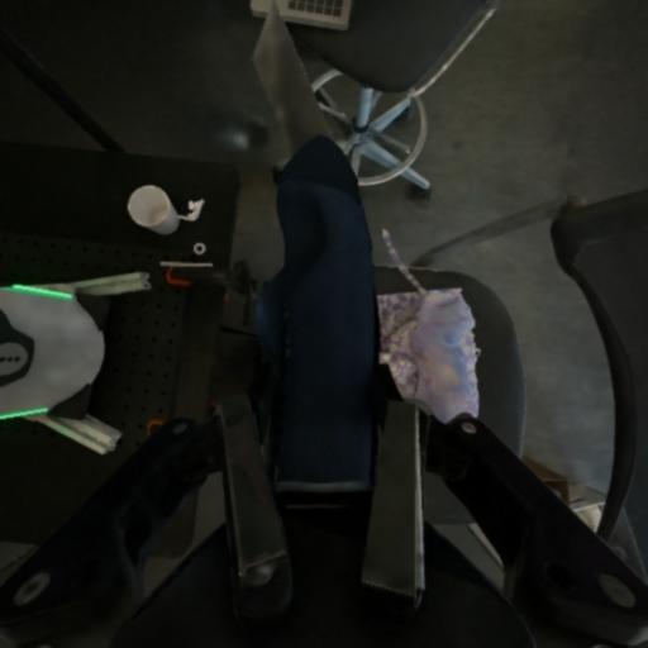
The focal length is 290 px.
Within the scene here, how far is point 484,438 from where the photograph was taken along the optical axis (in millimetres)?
99

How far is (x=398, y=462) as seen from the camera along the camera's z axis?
0.081m

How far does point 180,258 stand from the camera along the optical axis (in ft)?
1.431

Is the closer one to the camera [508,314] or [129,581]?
[129,581]

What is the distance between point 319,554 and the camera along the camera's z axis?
0.070m

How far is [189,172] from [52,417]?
41.2cm

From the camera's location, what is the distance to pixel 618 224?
0.302m

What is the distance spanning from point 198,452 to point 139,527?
2.5cm

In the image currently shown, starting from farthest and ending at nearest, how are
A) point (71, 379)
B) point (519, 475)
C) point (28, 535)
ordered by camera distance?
point (28, 535), point (71, 379), point (519, 475)

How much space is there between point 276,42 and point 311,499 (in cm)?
26.6

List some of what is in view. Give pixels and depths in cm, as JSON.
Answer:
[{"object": "white cup", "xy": [148, 201], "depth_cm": 43.4}, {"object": "office chair", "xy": [399, 44], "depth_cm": 58.1}, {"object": "dark garment", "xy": [322, 334], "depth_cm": 13.2}]

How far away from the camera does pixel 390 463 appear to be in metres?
0.080

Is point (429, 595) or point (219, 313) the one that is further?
point (219, 313)

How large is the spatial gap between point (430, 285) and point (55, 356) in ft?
1.866

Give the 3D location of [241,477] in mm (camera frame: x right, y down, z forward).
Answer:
(-22, 41, 77)

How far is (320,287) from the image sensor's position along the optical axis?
5.16 inches

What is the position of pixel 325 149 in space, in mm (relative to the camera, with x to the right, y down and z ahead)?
(1, -110, 182)

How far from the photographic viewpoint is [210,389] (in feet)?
1.459
